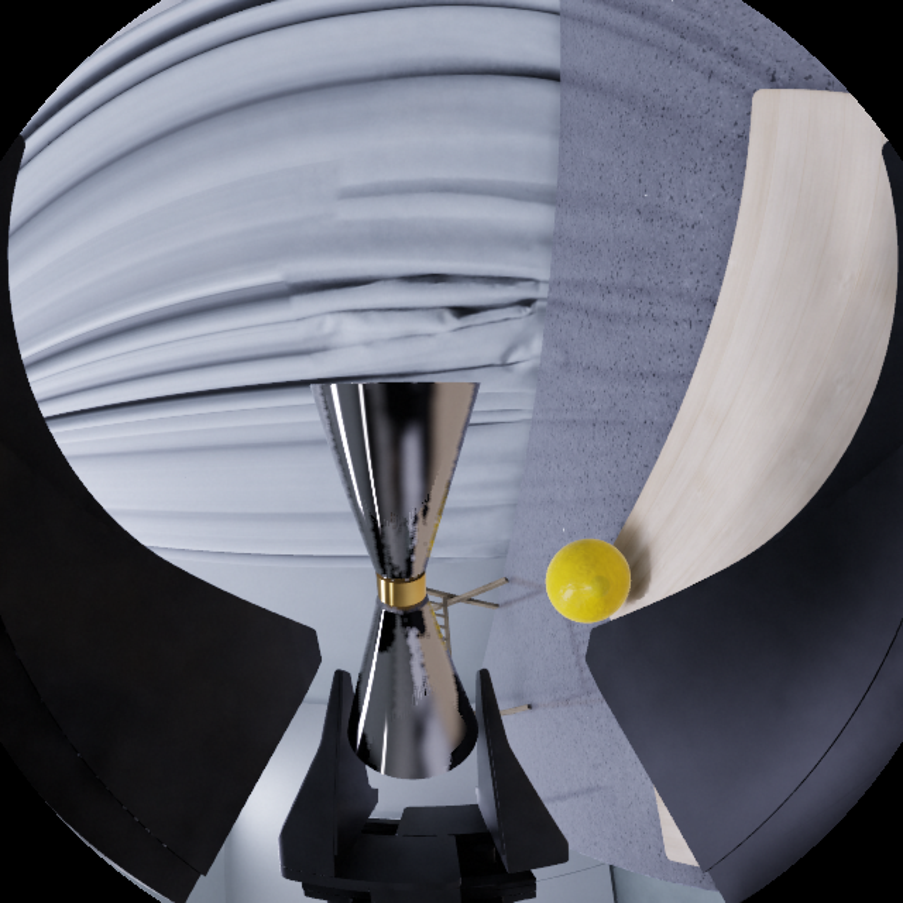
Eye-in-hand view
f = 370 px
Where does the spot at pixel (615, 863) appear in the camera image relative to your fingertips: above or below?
Below.

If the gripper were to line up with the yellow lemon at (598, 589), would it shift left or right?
Right.

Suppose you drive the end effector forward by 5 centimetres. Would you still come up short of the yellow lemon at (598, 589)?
Yes.

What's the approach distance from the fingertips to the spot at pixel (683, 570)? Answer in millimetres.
Roughly 95 millimetres.

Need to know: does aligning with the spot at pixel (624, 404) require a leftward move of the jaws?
No.

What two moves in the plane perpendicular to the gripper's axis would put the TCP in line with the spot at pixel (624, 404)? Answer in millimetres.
149 millimetres right, then 63 millimetres up.

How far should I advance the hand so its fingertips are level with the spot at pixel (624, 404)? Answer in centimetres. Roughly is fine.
Roughly 22 centimetres.

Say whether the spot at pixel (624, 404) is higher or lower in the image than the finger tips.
Higher.

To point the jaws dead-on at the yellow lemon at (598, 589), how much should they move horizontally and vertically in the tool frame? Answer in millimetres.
96 millimetres right, then 55 millimetres down.

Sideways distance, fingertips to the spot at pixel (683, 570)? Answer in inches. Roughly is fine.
6 inches right.

